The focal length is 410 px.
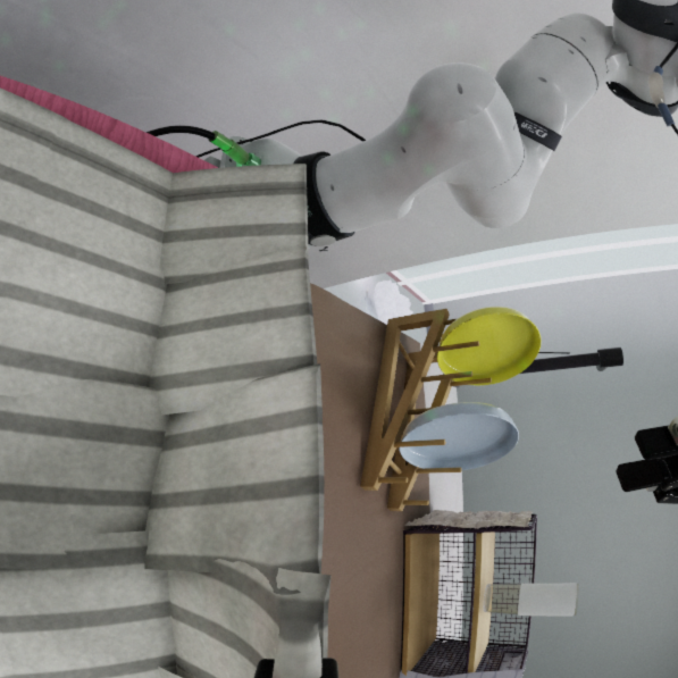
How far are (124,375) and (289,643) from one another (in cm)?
13.0

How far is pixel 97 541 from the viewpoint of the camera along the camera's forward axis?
121mm

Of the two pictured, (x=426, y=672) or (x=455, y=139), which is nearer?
(x=455, y=139)

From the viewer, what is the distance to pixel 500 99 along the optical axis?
33.0 cm

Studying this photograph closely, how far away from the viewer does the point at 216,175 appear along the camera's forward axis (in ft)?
0.686

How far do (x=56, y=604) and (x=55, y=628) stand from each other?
1.1 centimetres

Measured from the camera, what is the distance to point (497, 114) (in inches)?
13.18

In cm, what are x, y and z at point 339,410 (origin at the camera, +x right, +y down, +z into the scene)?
(0.0, 9.3, 52.4)

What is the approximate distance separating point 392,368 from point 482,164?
36.1 centimetres

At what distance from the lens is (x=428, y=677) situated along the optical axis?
54.2cm

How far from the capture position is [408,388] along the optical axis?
1.990ft

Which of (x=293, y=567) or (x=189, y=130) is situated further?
(x=189, y=130)

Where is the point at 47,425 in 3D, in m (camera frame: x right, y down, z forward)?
(-0.111, 0.029, 0.123)

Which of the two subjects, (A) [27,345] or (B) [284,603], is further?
(A) [27,345]

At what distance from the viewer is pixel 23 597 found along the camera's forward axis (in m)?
0.093

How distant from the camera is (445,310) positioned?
671 millimetres

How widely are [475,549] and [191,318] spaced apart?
633 millimetres
